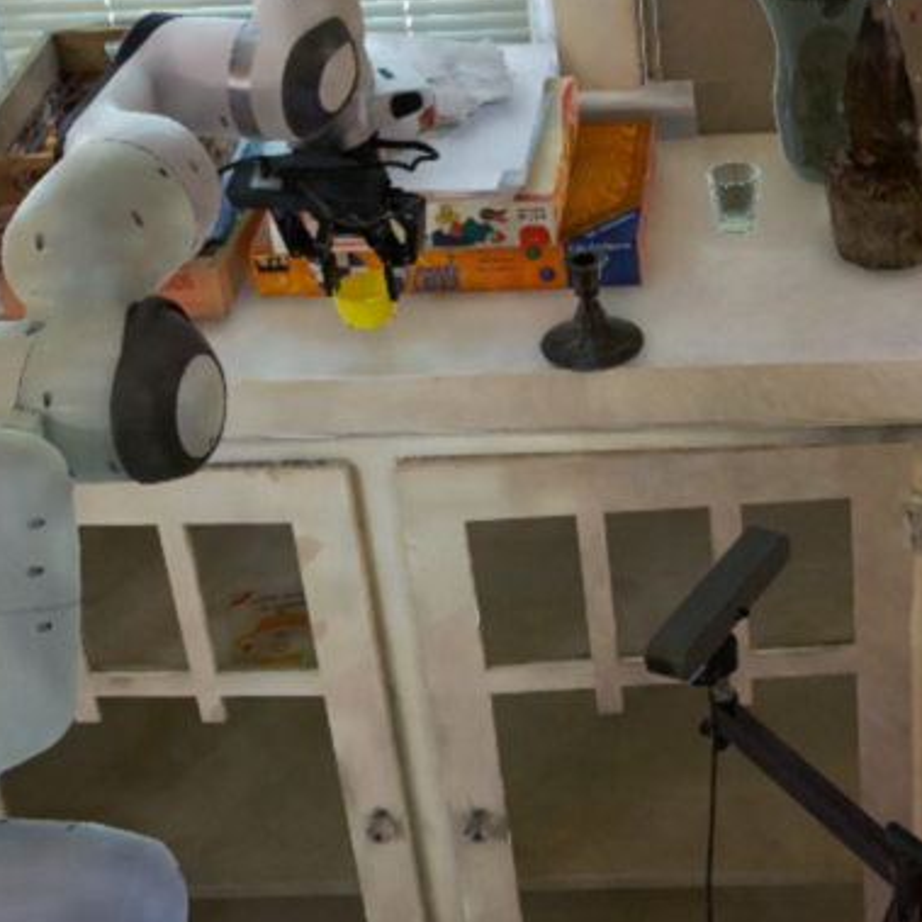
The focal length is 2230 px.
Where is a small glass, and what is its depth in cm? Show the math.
Pixel: (726, 181)
Endpoints: (733, 161), (733, 235)
Span in the image = 235 - 161 = 74 px
Physical span ≈ 7.5 cm
Distance = focal length * physical span / span in the image = 2230 * 7.5 / 74 = 226.0 cm
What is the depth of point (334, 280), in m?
2.011
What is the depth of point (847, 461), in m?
2.066
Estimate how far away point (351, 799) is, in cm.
227.4
